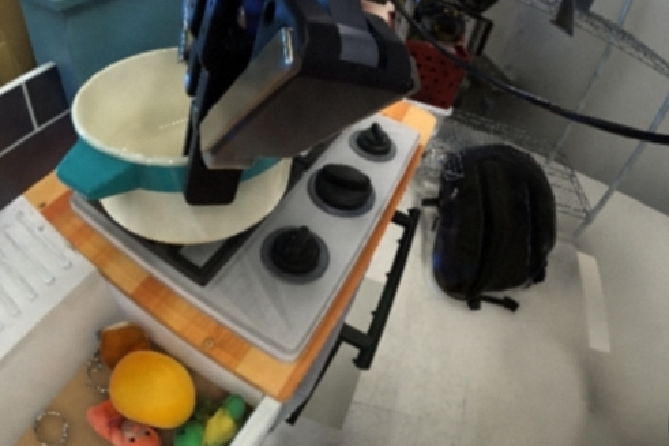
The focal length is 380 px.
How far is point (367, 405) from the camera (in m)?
0.69
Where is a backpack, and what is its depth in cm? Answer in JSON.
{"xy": [493, 253], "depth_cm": 87.7}
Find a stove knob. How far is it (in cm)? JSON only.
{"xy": [288, 255], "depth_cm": 24.8}
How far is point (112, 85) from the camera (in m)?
0.21
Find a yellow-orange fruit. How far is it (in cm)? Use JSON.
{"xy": [151, 398], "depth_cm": 20.9}
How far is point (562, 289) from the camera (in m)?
0.96
